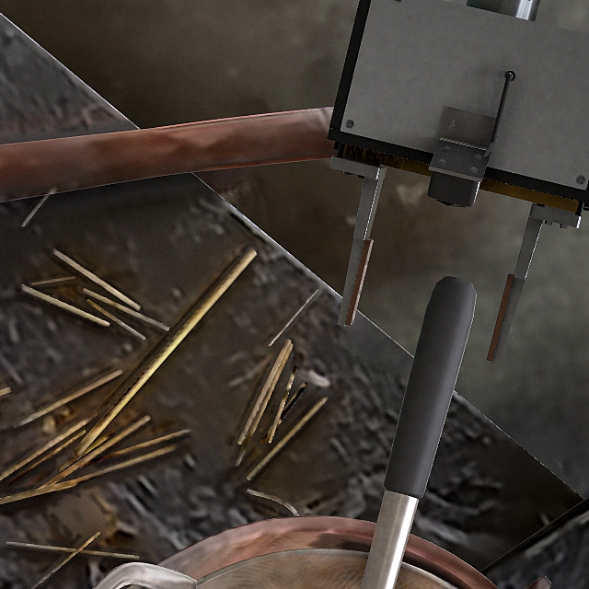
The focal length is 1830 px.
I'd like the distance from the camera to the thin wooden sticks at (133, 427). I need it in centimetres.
119.7 cm.
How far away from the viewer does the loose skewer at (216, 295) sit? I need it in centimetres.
122.8 cm.
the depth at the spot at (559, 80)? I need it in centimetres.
92.7 cm.
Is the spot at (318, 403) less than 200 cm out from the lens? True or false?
True.
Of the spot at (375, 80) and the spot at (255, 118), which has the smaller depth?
The spot at (375, 80).
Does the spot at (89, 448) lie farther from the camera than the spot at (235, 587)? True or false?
True.
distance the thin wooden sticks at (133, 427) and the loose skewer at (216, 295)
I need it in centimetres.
10.6 cm.
